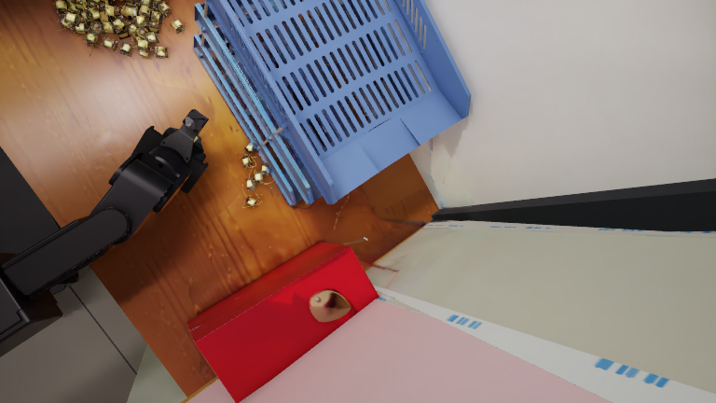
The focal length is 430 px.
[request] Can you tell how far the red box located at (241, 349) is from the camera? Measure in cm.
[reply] 63.1 centimetres
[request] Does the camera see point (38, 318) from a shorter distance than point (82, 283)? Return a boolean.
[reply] true
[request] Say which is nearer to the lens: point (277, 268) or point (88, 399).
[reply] point (277, 268)
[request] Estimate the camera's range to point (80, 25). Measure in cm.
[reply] 68.5 centimetres
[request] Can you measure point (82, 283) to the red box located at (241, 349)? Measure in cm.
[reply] 98.2 centimetres
